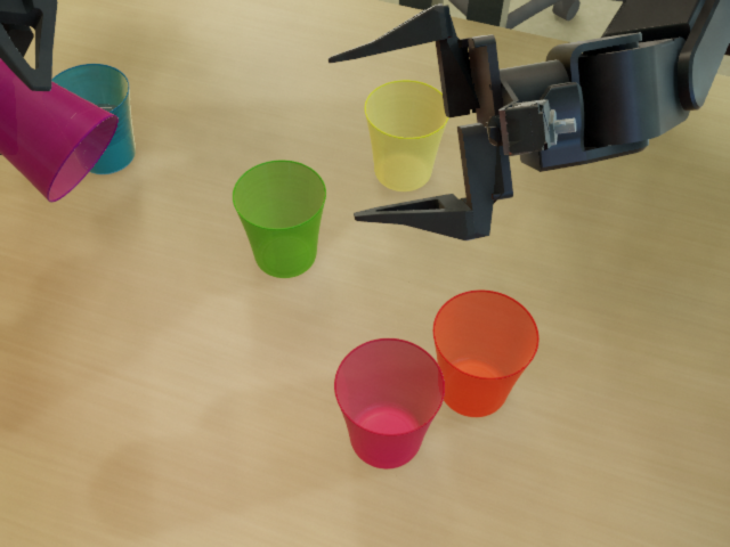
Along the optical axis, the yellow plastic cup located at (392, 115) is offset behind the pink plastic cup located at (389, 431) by 0.147m.
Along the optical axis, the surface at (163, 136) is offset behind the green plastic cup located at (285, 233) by 0.173m.
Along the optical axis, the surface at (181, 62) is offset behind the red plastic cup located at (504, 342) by 0.252m.
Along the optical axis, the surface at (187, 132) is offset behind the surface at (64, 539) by 0.248m.
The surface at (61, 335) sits 0.695m from the camera.
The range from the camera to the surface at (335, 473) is 0.625m.
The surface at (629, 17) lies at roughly 0.620m from the camera.
